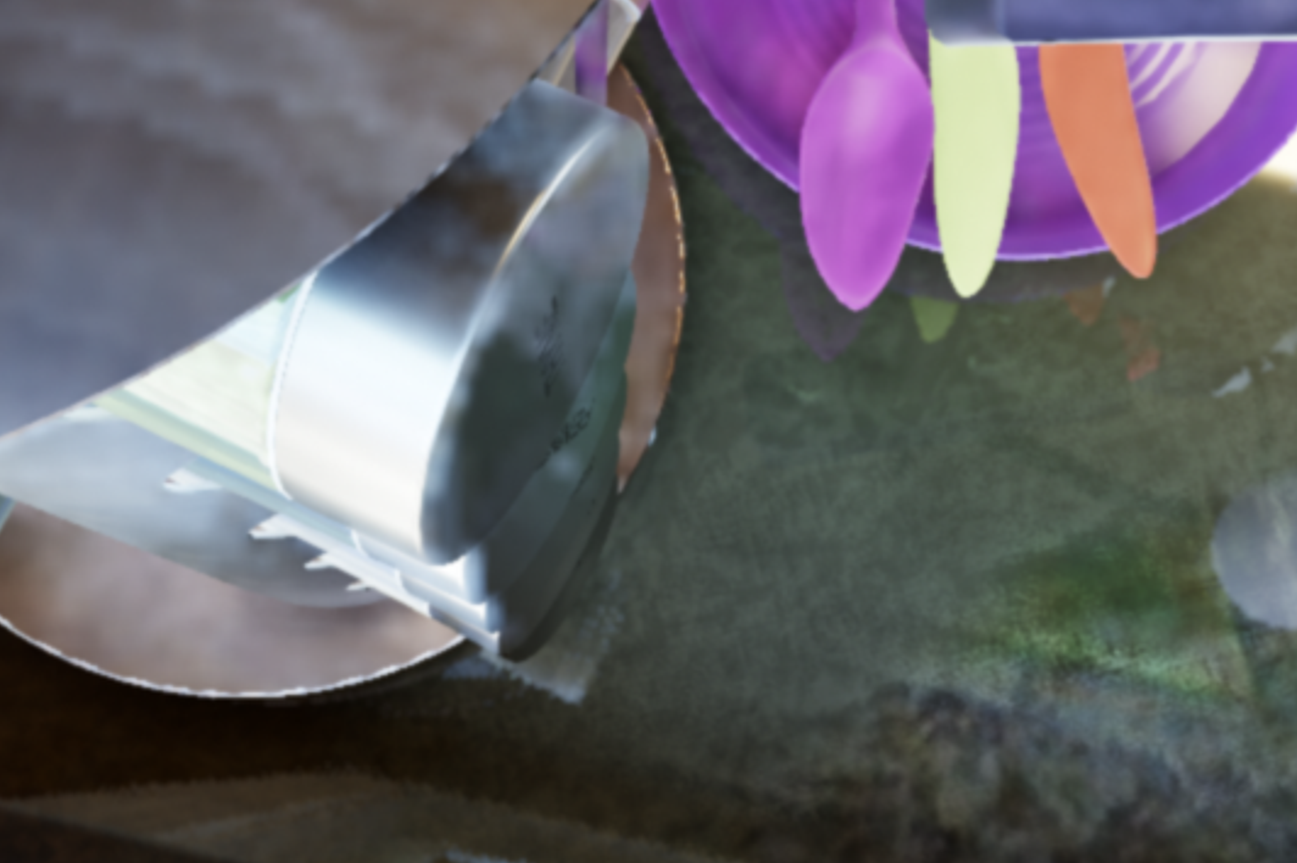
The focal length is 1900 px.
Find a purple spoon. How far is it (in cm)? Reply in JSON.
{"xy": [842, 154], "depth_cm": 46.1}
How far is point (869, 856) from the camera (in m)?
0.445
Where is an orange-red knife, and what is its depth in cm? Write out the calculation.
Pixel: (1100, 118)
Edges: (1068, 165), (1142, 151)
Apparent size = √((1142 − 1068)² + (165 − 151)²) = 75 px
Physical size ≈ 1.9 cm
Distance from the camera = focal length × physical size ÷ apparent size = 1900 × 1.9 ÷ 75 = 48.1 cm
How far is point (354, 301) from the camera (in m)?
0.150
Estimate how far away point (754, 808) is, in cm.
44.6
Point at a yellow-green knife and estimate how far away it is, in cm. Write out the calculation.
Pixel: (961, 140)
Edges: (934, 165), (1013, 162)
Apparent size = √((1013 − 934)² + (165 − 162)²) = 79 px
Physical size ≈ 2.0 cm
Distance from the camera = focal length × physical size ÷ apparent size = 1900 × 2.0 ÷ 79 = 48.1 cm
